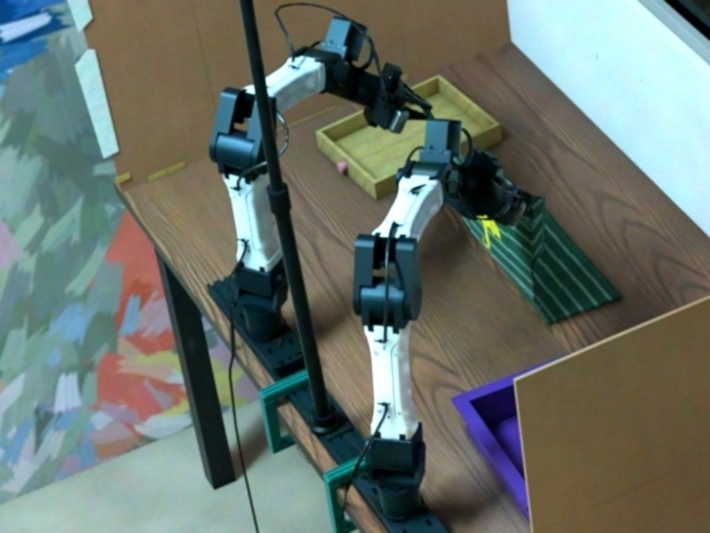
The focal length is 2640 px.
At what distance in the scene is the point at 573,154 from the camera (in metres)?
4.847

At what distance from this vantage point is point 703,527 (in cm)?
360.0

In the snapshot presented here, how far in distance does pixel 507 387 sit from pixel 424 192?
1.330ft

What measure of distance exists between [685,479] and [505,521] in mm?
647

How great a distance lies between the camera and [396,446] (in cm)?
404.1

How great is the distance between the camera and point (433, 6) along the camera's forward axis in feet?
16.496

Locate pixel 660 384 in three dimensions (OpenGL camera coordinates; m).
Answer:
(0.394, -0.152, -3.408)

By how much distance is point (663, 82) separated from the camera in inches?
179.18

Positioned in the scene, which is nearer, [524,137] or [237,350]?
[237,350]

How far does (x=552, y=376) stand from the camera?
3.312 metres

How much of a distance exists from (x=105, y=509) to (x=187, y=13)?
1124 mm

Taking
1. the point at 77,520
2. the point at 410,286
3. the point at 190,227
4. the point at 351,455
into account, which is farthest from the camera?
the point at 77,520

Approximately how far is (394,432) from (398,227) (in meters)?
0.320

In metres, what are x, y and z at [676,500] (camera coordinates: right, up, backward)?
(0.431, -0.314, -3.546)

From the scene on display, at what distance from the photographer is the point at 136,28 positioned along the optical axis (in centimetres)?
475.3

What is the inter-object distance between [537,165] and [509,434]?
0.723 m

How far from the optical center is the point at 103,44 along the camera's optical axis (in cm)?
473.8

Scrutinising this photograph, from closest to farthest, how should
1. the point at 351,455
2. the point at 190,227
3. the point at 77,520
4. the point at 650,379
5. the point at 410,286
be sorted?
1. the point at 650,379
2. the point at 410,286
3. the point at 351,455
4. the point at 190,227
5. the point at 77,520

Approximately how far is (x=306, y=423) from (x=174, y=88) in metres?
0.808

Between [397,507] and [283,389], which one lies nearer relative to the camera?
[397,507]

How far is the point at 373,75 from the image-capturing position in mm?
4521

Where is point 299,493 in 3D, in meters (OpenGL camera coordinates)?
(-0.111, -0.456, -5.318)
